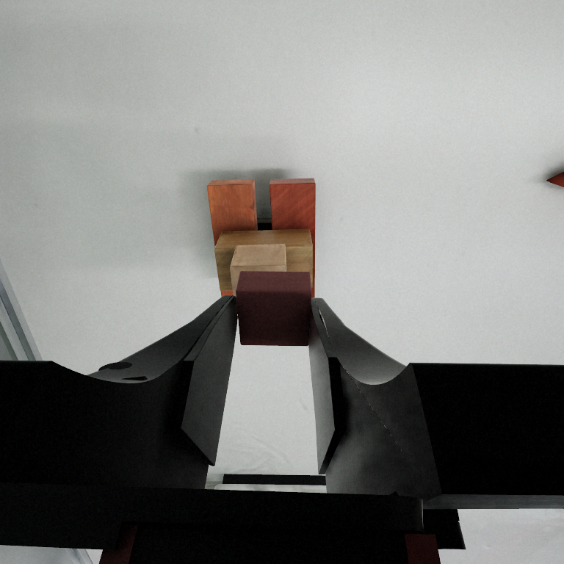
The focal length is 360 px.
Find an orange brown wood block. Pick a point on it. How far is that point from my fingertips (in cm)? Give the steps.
Where the fingertips would meet: pixel (274, 292), depth ≈ 14.7 cm
Orange brown wood block: pixel (226, 213), depth ≈ 23.3 cm
Forward = object depth - fingertip depth = 23.3 - 14.7 = 8.6 cm
Right of the fingertips ≈ -3.3 cm
Down from the fingertips ≈ -4.9 cm
Total distance = √(forward² + right² + down²) = √(8.6² + (-3.3)² + (-4.9)²) = 10.4 cm
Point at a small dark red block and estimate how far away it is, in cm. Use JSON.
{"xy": [278, 305], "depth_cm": 14.0}
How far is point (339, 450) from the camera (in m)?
0.090
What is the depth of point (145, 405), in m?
0.067
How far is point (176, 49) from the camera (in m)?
0.228
